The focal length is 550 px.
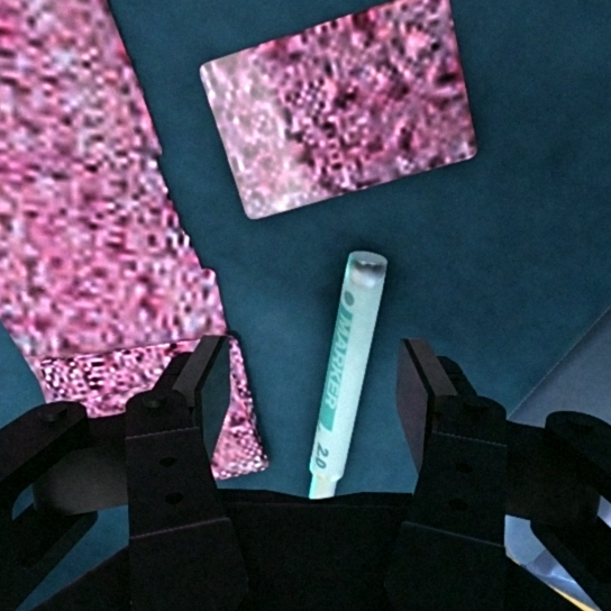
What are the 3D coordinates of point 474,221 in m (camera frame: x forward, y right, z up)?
(0.211, 0.065, 0.032)

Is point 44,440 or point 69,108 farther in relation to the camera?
point 69,108

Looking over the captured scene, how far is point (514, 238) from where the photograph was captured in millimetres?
213

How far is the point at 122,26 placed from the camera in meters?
0.186

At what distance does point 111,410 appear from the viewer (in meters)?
0.242

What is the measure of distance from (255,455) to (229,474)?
1.7cm

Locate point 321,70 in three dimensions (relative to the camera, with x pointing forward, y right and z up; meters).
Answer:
(0.189, 0.006, 0.081)

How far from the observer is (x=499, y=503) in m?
0.075

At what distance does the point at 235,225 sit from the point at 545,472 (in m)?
0.145

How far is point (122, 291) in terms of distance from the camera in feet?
0.735

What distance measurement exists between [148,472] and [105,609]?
19mm

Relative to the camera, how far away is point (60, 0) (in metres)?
0.182

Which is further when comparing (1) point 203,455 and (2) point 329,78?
(2) point 329,78

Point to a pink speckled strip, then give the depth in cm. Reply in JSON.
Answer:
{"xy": [44, 137], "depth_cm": 20.0}

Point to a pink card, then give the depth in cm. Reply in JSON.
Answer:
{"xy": [318, 118], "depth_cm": 19.4}

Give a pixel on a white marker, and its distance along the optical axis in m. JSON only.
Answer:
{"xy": [355, 335], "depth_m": 0.215}

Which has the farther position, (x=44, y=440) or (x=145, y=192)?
(x=145, y=192)

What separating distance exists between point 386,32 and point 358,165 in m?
0.045

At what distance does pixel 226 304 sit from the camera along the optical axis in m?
0.228

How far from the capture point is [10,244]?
0.217 meters
